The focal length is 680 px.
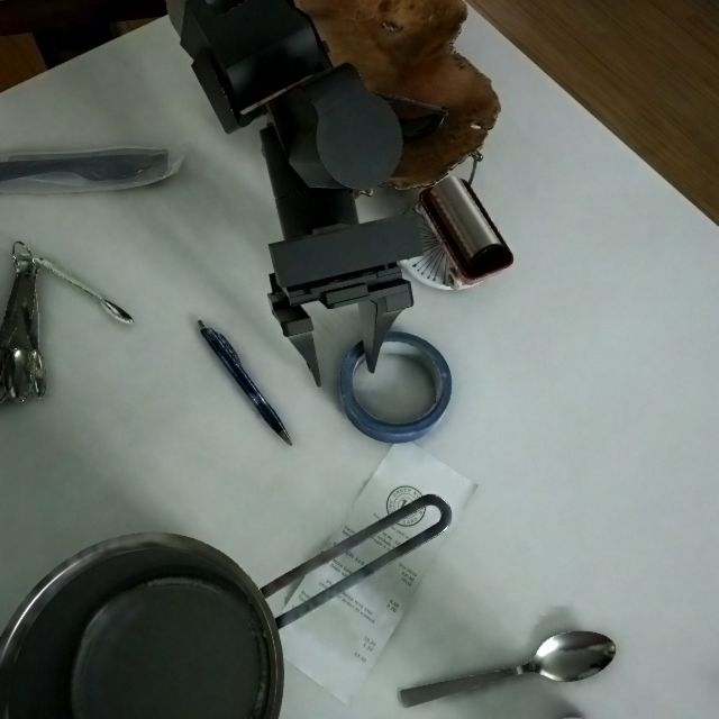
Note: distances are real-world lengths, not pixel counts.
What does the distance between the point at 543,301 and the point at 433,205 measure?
0.451 ft

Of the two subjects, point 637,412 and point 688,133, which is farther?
point 688,133

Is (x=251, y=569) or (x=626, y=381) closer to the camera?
(x=251, y=569)

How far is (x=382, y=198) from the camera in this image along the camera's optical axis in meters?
0.678

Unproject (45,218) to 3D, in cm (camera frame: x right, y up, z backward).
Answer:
(-29.8, 13.4, -64.8)

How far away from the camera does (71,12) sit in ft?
2.713

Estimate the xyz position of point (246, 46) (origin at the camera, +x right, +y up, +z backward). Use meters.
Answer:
(-0.072, 0.198, -0.433)

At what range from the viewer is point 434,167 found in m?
0.634

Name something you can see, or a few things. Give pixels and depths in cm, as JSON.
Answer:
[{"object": "black sunglasses", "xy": [427, 128], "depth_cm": 66.3}, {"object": "metal measuring spoons", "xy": [30, 369], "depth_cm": 58.1}, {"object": "small spoon", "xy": [565, 655], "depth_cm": 51.6}, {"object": "silver metal pot", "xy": [93, 618], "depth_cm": 50.4}, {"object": "plastic packet", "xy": [81, 165], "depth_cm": 64.8}, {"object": "silver cylinder", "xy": [480, 231], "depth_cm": 58.9}]

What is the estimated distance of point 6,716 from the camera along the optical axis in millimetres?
401

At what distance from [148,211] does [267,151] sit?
0.234 meters

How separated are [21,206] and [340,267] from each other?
405 millimetres

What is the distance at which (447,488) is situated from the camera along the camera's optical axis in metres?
0.564

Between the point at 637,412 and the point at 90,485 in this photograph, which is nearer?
the point at 90,485

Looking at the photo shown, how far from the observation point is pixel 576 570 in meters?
0.544

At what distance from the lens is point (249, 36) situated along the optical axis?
17.07 inches

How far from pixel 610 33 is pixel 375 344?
168.5 cm

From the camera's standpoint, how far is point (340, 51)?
72.9 cm
